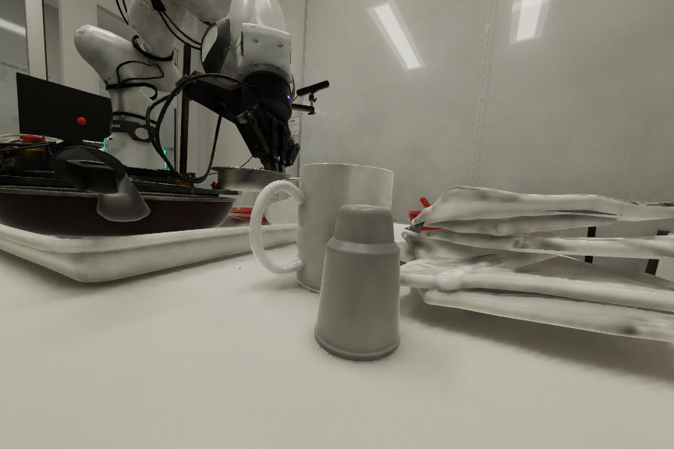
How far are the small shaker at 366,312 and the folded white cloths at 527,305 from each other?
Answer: It comes to 8.7 centimeters.
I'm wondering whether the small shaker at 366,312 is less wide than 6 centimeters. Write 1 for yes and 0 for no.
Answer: 1
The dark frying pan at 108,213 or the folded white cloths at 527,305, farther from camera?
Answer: I think the dark frying pan.
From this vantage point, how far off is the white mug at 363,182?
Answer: Approximately 17.2 centimeters.
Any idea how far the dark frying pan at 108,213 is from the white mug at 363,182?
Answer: It comes to 27.7 centimeters.
